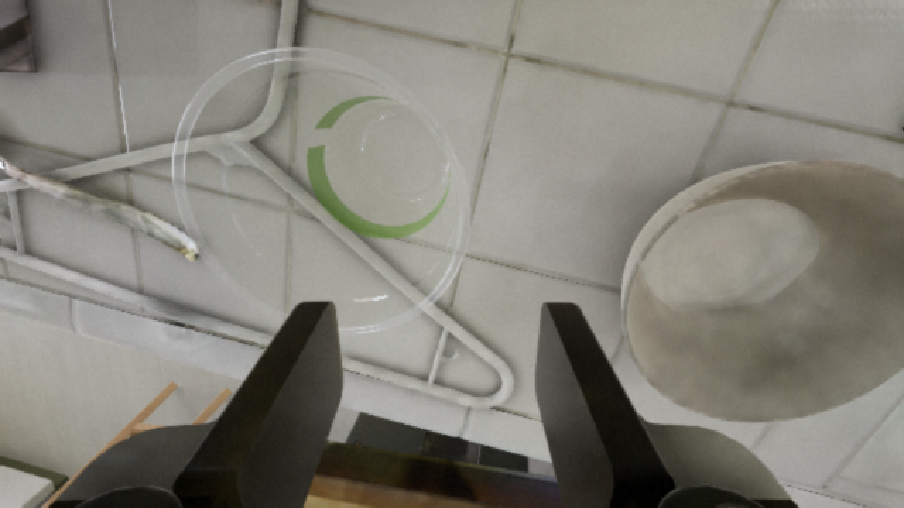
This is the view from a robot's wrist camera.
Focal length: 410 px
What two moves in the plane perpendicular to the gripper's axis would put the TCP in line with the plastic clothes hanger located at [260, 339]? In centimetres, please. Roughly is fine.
left: 13 cm / down: 12 cm

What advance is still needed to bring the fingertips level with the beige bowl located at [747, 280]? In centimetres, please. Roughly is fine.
14 cm

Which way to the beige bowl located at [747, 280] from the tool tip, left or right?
right

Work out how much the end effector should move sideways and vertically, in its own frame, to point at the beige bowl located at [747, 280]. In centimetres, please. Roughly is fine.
right: 17 cm / down: 6 cm

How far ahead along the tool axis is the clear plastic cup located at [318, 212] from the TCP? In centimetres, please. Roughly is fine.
12 cm

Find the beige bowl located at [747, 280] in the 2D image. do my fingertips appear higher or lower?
lower

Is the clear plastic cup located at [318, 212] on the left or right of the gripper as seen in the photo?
left

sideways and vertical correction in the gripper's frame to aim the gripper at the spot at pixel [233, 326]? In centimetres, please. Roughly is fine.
left: 15 cm / down: 12 cm

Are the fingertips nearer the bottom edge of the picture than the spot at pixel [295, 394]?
no

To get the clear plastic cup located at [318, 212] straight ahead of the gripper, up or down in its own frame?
down

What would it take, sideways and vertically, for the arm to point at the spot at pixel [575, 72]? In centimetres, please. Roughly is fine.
right: 6 cm / up: 5 cm

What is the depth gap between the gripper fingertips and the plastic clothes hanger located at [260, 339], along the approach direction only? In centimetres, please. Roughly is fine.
18 cm

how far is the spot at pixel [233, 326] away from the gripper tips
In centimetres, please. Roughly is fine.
26 cm

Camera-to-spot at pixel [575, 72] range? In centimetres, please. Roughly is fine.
21 cm

